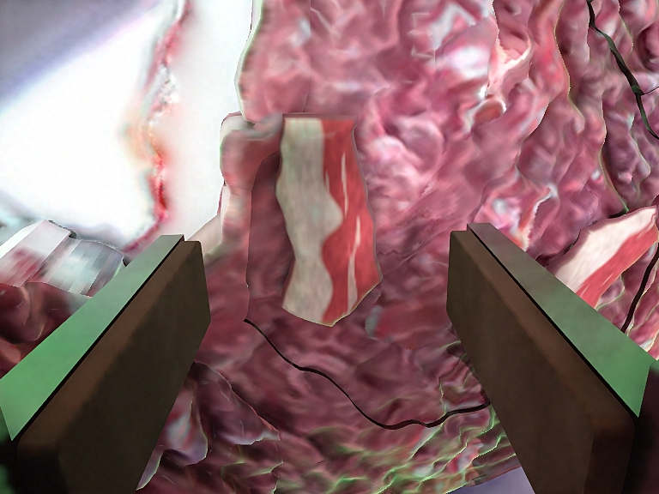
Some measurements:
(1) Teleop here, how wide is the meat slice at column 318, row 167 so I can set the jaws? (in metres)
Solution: 0.022 metres
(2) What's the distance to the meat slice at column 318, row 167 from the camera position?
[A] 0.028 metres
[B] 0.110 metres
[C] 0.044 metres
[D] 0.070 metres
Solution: [B]
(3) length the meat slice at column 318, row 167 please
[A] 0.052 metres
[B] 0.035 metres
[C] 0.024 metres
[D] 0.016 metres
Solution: [A]
